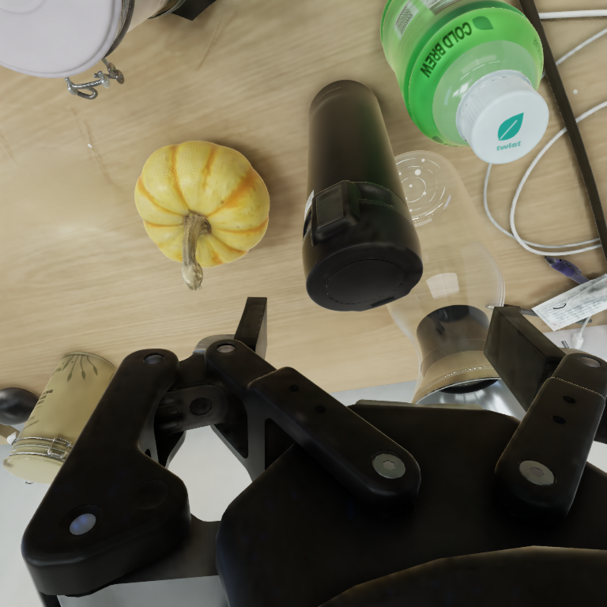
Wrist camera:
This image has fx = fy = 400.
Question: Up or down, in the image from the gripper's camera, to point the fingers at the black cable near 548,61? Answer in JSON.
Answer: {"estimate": "up"}

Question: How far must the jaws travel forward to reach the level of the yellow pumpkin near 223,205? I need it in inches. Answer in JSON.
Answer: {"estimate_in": 8.0}

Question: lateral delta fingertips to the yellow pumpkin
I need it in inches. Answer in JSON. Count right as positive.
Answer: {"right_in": -4.2}

